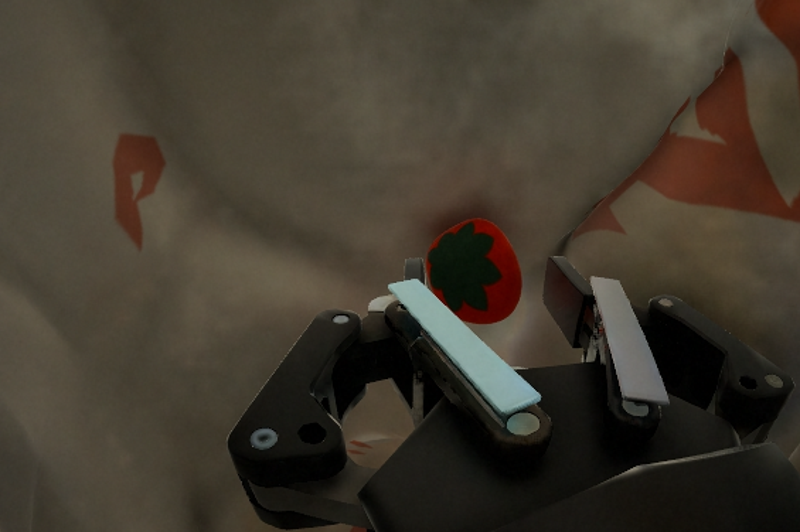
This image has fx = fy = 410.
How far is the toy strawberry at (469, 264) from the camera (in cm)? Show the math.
Actual size ≈ 4.5 cm
Endpoints: (451, 227), (498, 321)
Apparent size = √((498 − 451)² + (321 − 227)²) = 105 px
Distance = focal length × actual size ÷ apparent size = 410 × 4.5 ÷ 105 = 17.6 cm
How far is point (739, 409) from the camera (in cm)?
7.2
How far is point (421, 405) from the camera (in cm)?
10.0
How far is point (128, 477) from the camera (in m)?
0.10
